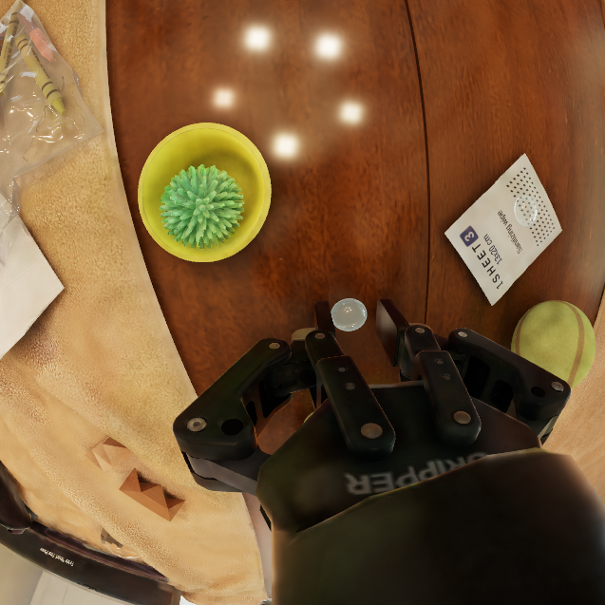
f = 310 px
further back: pixel (393, 298) or the dark wooden block located at (169, 507)	the dark wooden block located at (169, 507)
depth reading for the light wooden block located at (111, 451)	18.7 centimeters
the green spiky ball located at (198, 217) depth estimate	11.9 centimeters
the white paper packet located at (494, 251) depth estimate	16.1 centimeters
direct distance the long dark bar located at (103, 559)–the green spiky ball located at (198, 217)	56.3 centimeters
